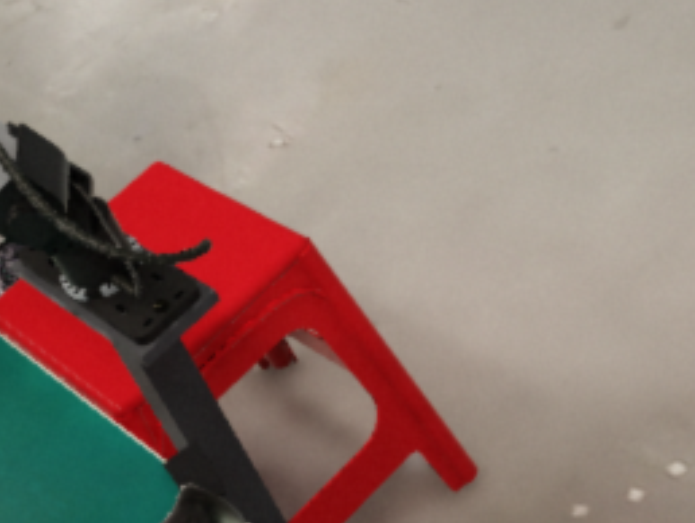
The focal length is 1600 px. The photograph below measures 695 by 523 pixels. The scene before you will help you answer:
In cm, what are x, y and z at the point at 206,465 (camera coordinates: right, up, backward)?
(-10.5, -15.0, -119.0)

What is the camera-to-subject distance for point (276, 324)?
1.769 m

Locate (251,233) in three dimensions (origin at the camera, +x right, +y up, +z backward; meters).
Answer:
(-0.107, 0.031, -1.790)

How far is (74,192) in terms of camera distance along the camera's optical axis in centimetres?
133.0

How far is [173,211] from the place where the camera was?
186.2cm

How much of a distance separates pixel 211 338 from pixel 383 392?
27.2 cm

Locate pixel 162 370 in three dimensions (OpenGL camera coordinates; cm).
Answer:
(-16.4, -9.7, -142.0)

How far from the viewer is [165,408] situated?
1.442m

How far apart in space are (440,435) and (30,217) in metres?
0.833

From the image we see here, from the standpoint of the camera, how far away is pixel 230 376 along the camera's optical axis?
1.748 metres

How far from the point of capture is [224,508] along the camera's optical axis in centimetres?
115.3

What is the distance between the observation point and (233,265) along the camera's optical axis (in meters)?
1.762

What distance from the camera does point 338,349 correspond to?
1.836 m

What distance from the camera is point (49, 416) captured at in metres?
1.291
